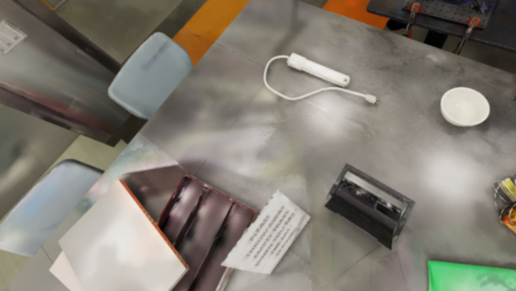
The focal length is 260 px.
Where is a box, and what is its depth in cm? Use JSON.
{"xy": [109, 273], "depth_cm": 79.5}
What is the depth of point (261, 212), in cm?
60.9
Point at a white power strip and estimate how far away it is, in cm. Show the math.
Position in the image: (293, 60)
Edge pixels: (288, 58), (349, 82)
Apparent size = sqrt((349 - 288)^2 + (82 - 58)^2) = 66 px
Real size ≈ 26.0 cm
Distance from the camera = focal length * real size / apparent size = 260 * 26.0 / 66 = 102.4 cm
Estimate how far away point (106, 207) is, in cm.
88.9
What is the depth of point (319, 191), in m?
0.842
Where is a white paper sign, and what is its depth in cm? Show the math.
Position in the image: (264, 242)
Edge pixels: (244, 270), (294, 204)
Apparent size = sqrt((294 - 244)^2 + (270 - 204)^2) = 83 px
Real size ≈ 20.7 cm
Distance from the camera = focal length * real size / apparent size = 260 * 20.7 / 83 = 64.8 cm
